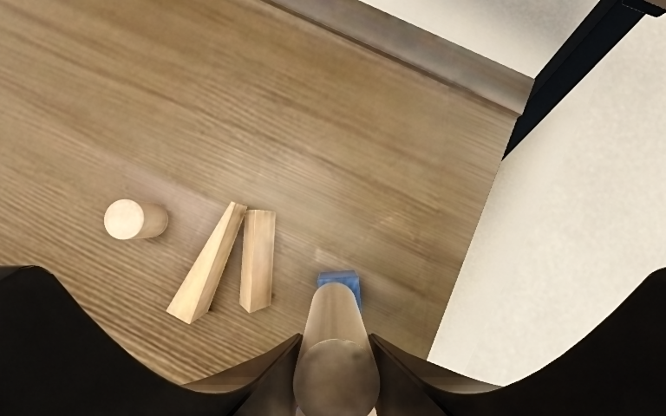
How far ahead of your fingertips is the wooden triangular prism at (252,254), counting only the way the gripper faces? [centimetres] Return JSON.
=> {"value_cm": 8.5}
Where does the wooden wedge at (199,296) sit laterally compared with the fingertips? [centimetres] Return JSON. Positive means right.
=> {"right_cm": -9.5}
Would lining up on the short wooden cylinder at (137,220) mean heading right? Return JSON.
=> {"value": false}
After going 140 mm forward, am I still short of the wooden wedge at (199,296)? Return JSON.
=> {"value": false}
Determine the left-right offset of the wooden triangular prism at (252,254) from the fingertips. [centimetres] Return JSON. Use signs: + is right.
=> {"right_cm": -5.9}
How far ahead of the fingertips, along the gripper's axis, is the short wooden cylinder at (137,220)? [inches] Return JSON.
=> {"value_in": 3.5}
